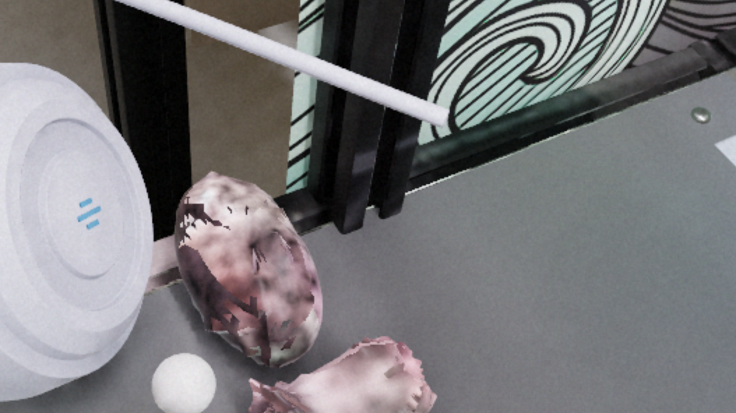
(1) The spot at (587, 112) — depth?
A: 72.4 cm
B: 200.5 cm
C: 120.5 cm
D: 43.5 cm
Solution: D
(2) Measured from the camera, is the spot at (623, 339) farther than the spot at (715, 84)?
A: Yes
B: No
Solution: B
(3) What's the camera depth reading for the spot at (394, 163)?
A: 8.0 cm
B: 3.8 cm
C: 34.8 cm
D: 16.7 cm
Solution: C
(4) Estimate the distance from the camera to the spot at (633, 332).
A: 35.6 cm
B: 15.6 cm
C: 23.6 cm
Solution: A
